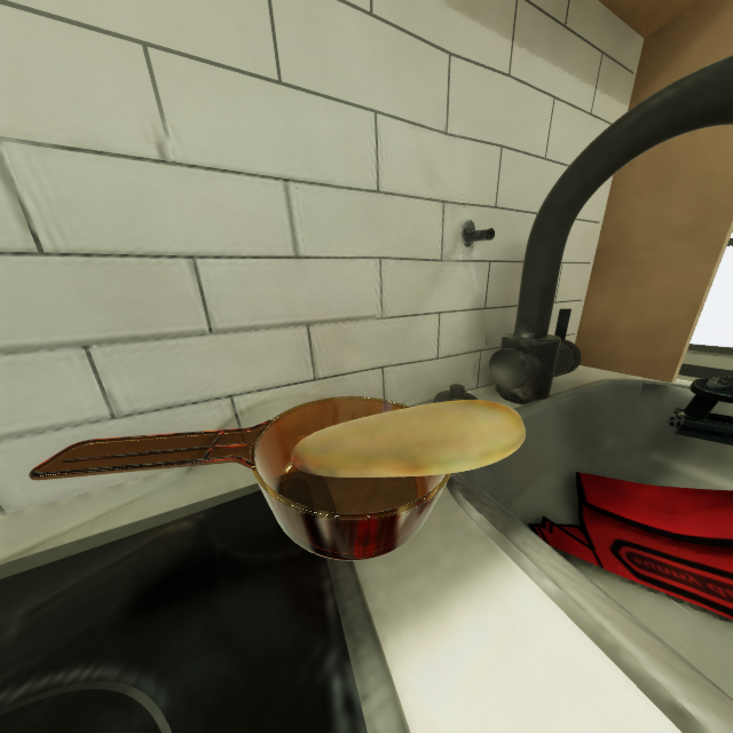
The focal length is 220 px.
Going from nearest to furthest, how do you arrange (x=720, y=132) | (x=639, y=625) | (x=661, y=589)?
(x=639, y=625)
(x=661, y=589)
(x=720, y=132)

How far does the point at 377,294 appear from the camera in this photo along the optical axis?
0.484ft

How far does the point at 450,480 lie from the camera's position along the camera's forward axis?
103mm

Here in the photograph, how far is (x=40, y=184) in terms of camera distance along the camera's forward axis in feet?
0.274

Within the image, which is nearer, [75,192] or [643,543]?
[75,192]

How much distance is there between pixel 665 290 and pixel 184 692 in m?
0.366

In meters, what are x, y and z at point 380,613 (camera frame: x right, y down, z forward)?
(0.004, 0.071, 0.064)

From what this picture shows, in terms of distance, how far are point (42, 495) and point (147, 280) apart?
11.5 cm

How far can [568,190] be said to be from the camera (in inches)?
5.03

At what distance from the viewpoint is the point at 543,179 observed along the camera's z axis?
179 mm

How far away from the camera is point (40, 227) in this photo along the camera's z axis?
8.6cm

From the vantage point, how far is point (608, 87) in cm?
18.3

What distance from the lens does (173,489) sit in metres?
0.111

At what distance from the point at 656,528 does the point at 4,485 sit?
335 mm

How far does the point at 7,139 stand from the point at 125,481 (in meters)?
0.147

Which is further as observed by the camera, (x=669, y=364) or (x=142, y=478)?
(x=669, y=364)

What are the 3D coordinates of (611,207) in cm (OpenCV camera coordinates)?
(24.0, -15.6, 21.7)
